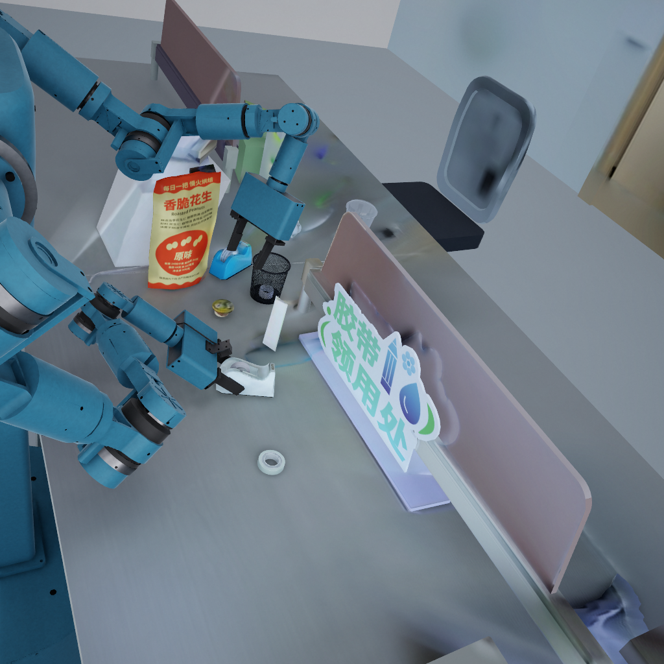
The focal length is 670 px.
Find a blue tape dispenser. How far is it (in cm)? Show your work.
Location: (224, 273)
Opposite edges: (209, 272), (251, 248)
Size in the image = √((251 − 209)² + (272 − 248)²) = 48 px
Physical size ≈ 12.5 cm
Depth = focal length × physical size ÷ size in the image = 670 × 12.5 ÷ 48 = 174.5 cm
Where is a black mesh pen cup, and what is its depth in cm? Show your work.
Location: (268, 301)
Opposite edges: (259, 302), (276, 253)
Size in the image = √((276 − 259)² + (302 − 253)²) = 52 px
Physical size ≈ 12.6 cm
Depth = focal length × physical size ÷ size in the image = 670 × 12.6 ÷ 52 = 162.3 cm
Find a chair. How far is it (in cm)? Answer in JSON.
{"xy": [473, 161], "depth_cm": 291.4}
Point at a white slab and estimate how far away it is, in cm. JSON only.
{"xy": [278, 312], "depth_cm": 139.8}
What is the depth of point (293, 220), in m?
1.35
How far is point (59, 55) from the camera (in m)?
1.18
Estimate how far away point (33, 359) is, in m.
0.76
